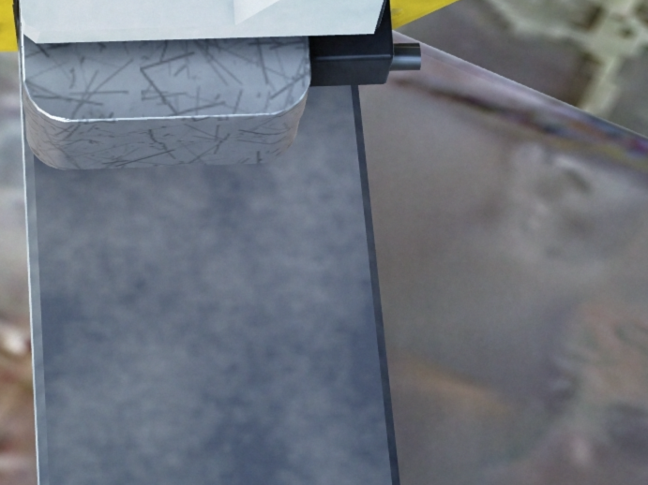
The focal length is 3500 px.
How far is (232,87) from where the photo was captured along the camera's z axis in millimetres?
507

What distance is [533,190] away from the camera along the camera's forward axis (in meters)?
0.698

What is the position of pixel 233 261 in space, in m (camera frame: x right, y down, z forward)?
(-0.015, 0.003, 0.582)

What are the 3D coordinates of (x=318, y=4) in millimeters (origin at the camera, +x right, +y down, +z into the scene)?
(-1, -34, 496)

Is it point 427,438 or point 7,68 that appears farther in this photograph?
point 7,68

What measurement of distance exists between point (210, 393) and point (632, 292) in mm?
139

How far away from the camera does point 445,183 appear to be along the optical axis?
69.9 centimetres

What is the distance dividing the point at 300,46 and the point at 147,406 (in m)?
0.083

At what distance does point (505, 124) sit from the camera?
27.87 inches

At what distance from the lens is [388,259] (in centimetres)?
68.7

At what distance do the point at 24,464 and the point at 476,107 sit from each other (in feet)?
0.406

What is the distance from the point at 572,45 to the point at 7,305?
102.4 cm

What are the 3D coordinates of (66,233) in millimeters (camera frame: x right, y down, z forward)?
(-43, -1, 583)

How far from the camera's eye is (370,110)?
71.0 centimetres

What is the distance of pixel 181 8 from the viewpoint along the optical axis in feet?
1.647

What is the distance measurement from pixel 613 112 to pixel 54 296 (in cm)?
109.7

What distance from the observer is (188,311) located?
0.577 metres

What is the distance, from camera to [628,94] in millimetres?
1663

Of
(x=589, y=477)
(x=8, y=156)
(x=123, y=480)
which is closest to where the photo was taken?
(x=123, y=480)

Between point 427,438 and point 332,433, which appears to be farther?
point 427,438

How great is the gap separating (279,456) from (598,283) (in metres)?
0.138

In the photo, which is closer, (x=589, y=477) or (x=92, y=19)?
(x=92, y=19)

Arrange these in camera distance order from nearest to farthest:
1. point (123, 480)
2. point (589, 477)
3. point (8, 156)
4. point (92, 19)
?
point (92, 19) → point (123, 480) → point (589, 477) → point (8, 156)
